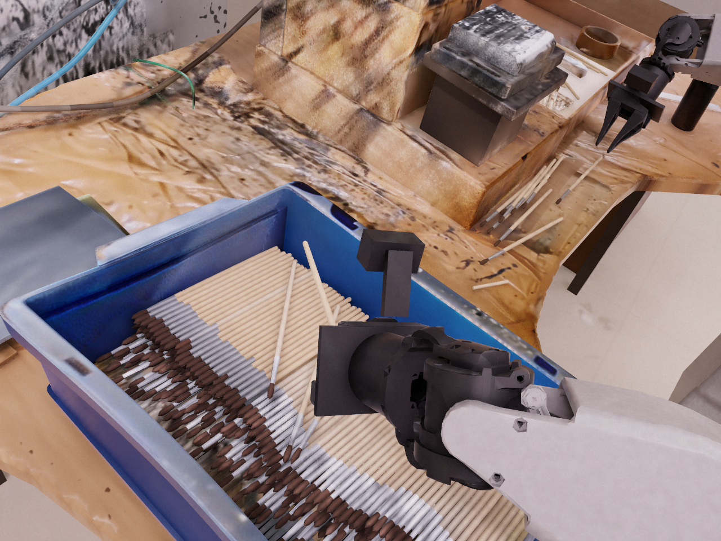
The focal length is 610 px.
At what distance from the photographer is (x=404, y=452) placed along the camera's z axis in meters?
0.576

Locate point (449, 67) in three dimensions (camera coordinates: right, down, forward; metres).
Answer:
(0.119, -0.273, 0.828)

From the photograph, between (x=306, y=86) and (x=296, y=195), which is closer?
(x=296, y=195)

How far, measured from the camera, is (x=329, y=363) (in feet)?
1.451

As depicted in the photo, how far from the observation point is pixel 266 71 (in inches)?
41.12

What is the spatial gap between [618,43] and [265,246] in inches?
43.84

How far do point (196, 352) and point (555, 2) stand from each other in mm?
1385

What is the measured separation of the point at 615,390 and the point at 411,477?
0.250 meters

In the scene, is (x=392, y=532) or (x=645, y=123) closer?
(x=392, y=532)

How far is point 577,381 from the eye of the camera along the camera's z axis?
0.363 meters

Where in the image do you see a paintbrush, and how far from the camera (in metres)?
(268, 342), 0.642 metres

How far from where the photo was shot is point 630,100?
1.054m

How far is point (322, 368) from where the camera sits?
440 millimetres

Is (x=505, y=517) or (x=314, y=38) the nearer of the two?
(x=505, y=517)

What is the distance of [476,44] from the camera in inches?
32.25

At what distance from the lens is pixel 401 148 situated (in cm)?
93.9

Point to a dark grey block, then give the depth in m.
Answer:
(520, 58), 0.800 m

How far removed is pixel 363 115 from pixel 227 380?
51.8cm

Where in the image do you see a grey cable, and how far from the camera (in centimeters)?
(6,107), 83.2 centimeters

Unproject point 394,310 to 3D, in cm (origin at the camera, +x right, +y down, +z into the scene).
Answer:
(2.5, 2.9, 44.5)
